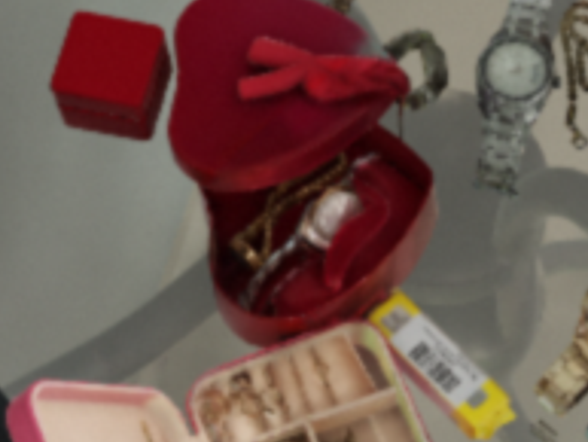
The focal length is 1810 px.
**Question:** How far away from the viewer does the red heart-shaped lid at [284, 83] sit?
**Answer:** 0.967 m

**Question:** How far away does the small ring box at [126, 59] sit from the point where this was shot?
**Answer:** 1.002 m

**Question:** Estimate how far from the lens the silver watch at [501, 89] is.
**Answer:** 1.008 m

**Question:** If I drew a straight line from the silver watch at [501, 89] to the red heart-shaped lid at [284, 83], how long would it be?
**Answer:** 0.127 m

